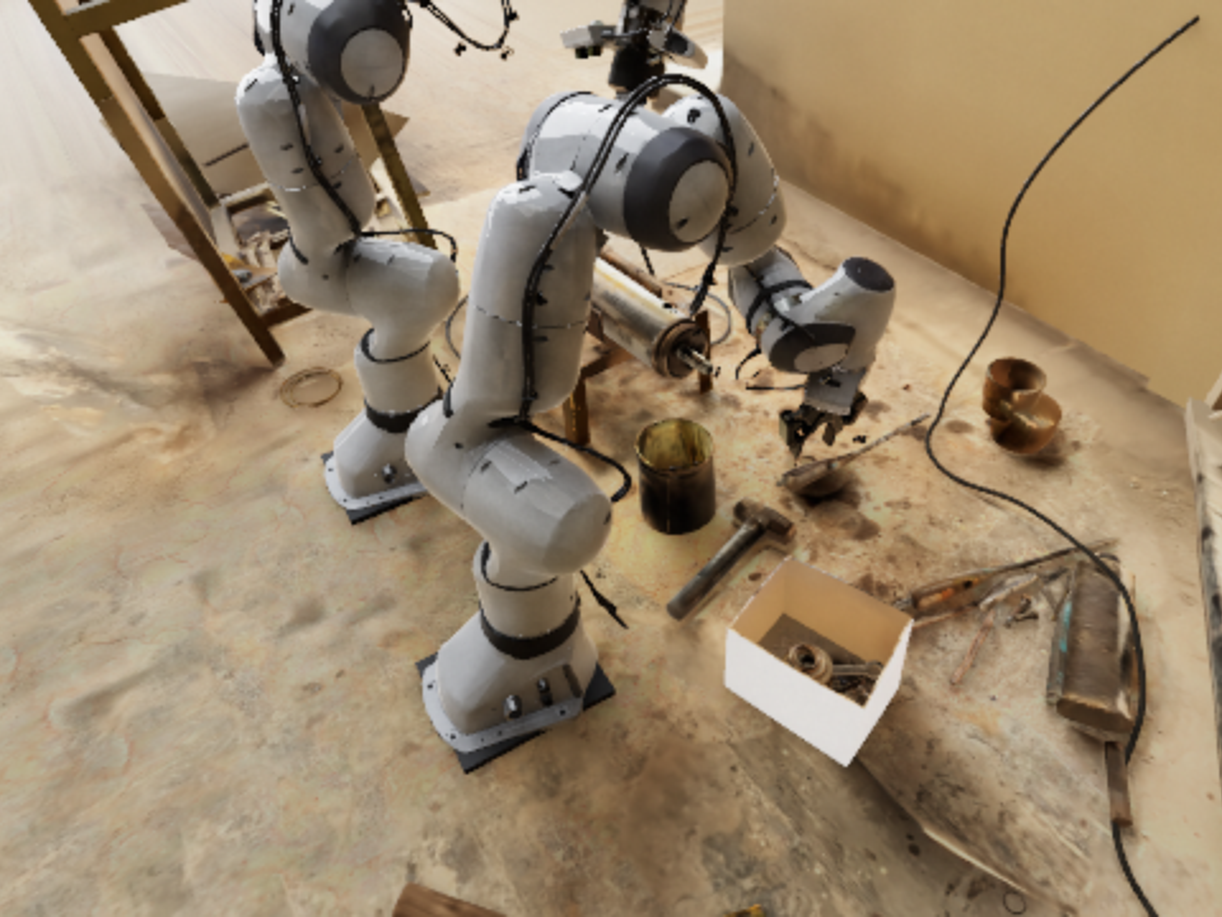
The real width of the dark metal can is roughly 108 mm.
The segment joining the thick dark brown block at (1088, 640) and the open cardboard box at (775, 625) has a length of 386 mm.
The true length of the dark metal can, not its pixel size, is 171 mm.
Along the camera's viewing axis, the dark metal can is 1255 mm out.
